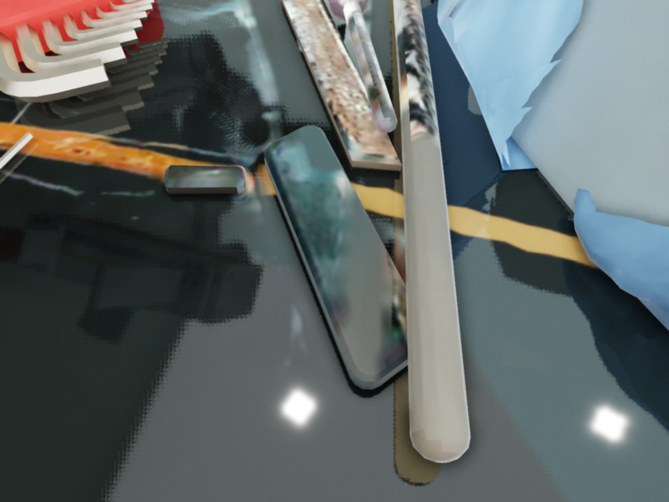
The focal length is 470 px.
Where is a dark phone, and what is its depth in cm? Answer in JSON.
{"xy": [366, 344], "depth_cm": 14.2}
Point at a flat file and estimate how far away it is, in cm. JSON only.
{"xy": [352, 107], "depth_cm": 21.2}
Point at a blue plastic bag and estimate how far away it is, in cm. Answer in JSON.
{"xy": [495, 52], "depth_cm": 15.4}
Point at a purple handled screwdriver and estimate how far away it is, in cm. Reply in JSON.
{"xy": [359, 30], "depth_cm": 22.8}
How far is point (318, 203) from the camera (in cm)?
17.4
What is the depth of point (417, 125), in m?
0.181
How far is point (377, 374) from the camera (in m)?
0.138
